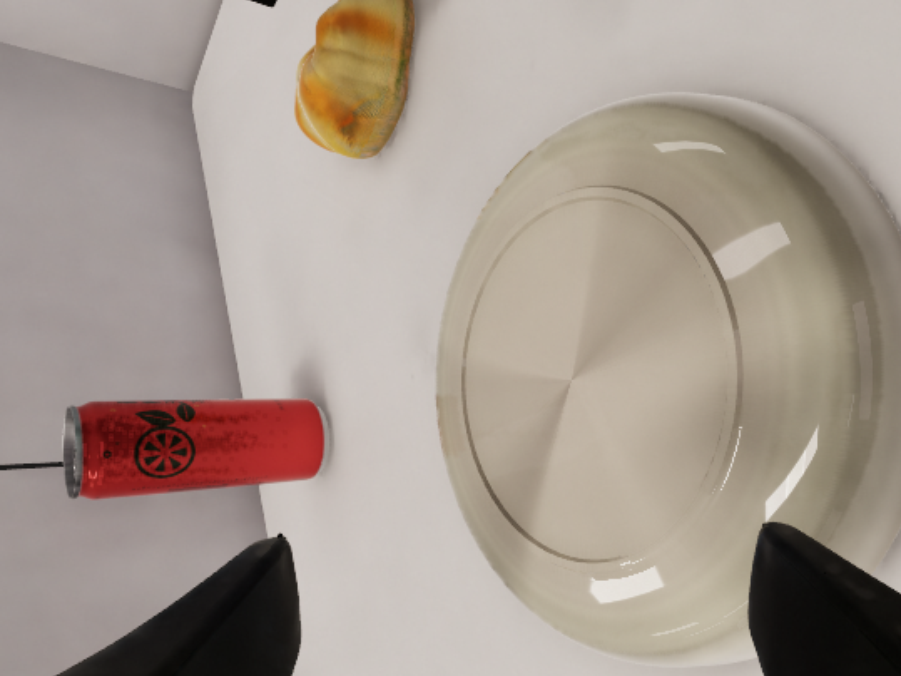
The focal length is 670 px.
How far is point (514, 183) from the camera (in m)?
0.264
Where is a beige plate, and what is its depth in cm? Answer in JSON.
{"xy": [575, 357], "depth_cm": 23.6}
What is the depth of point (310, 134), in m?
0.408
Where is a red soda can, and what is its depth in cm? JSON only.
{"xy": [142, 462], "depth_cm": 38.4}
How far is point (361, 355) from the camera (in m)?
0.427
